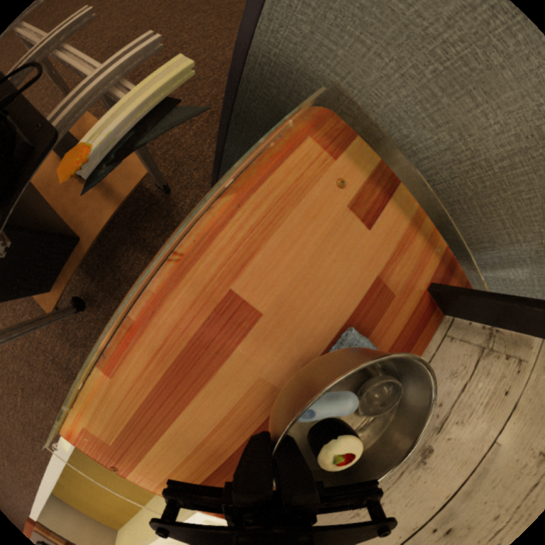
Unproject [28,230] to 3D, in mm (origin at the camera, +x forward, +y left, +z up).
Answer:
(251, 379, 65)

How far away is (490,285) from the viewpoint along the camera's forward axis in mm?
252

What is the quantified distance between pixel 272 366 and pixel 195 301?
0.075 meters

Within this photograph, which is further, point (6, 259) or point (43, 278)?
point (43, 278)

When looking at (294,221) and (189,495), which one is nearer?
(189,495)

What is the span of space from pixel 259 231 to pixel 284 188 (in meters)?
0.038

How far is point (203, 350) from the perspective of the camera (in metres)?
0.166

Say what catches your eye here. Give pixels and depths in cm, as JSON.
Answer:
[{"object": "measuring scoop", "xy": [389, 393], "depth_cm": 15.7}, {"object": "sushi roll", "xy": [341, 445], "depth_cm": 12.6}]

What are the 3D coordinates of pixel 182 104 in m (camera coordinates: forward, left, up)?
(0.623, 0.284, 0.527)

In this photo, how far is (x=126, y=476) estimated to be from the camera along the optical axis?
151 millimetres

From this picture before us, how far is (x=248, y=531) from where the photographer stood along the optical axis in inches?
2.10

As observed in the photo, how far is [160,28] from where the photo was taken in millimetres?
566

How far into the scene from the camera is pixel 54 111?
123 millimetres

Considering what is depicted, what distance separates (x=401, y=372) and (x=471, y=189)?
0.183m

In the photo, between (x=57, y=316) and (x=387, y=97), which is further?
(x=57, y=316)

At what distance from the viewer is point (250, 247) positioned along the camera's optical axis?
0.561 feet

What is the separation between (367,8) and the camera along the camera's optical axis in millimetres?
95

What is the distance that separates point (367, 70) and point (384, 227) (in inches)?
5.48
